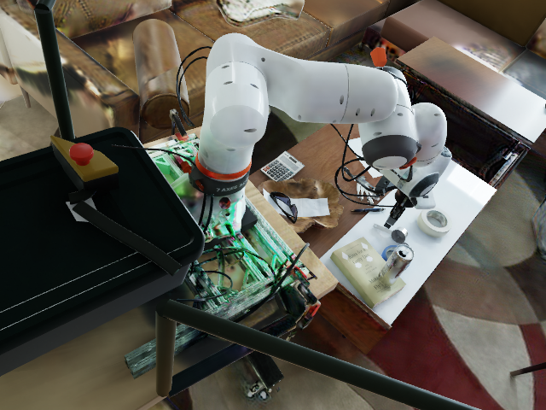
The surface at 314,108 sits 2.6 feet from the camera.
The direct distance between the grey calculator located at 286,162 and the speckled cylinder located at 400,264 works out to 2.0 feet.
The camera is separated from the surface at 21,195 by 2.7 feet.
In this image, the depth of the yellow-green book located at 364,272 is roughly 4.7 feet.
